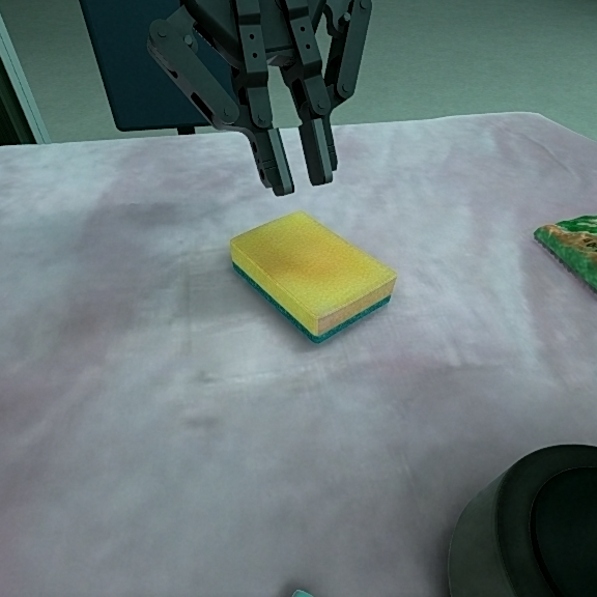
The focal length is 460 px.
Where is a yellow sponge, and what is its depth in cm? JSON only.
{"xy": [325, 276], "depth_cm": 30.2}
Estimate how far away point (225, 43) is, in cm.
24.3
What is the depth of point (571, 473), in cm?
16.7
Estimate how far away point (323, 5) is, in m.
0.260
